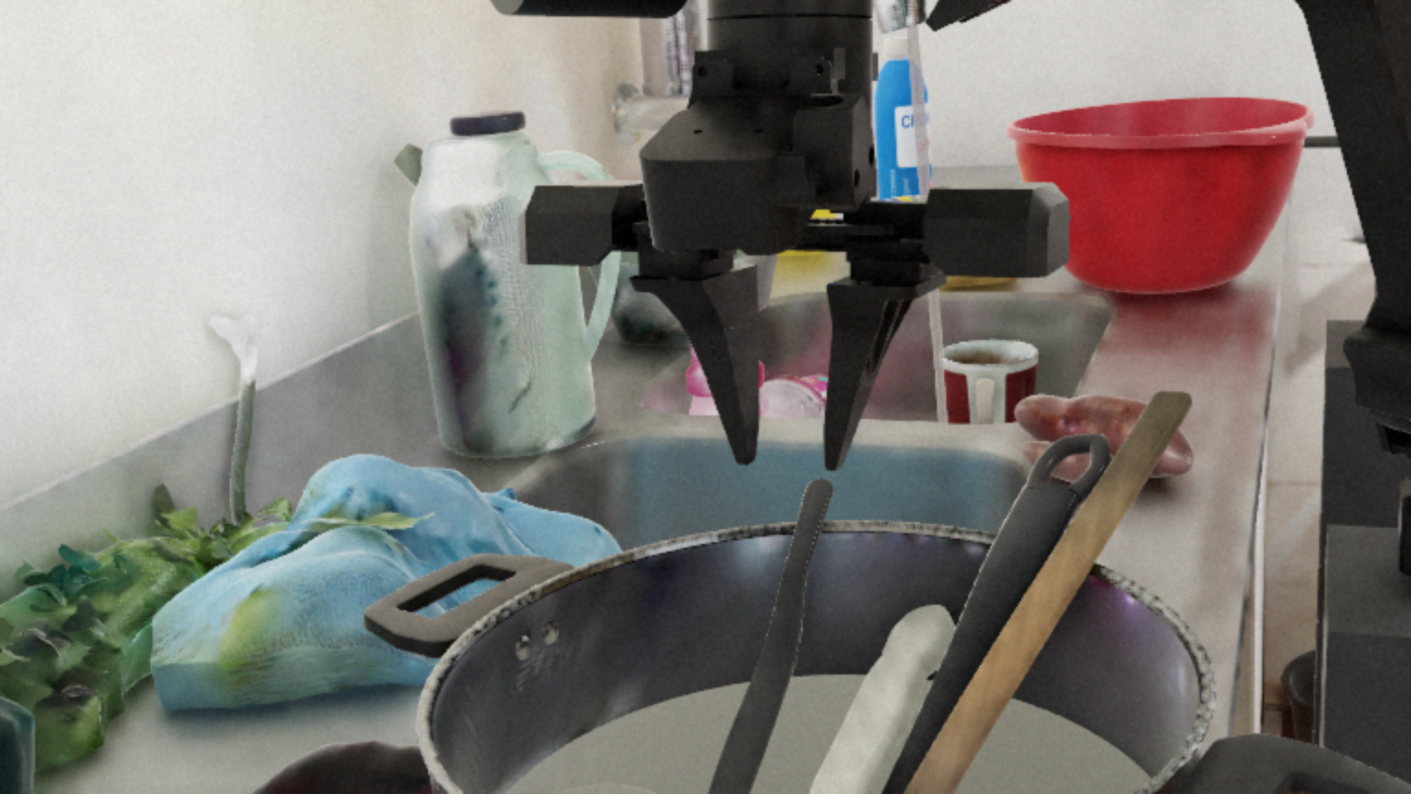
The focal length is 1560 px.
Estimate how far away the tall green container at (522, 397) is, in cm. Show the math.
Physical size ≈ 21.9 cm
Edges: (497, 134), (550, 449)
Size in pixels = √((550 − 497)² + (449 − 134)²) = 319 px
Distance = focal length × physical size ÷ size in pixels = 1560 × 21.9 ÷ 319 = 107.1 cm
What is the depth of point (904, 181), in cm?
176.3
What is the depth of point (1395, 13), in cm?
64.1
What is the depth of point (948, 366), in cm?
137.3
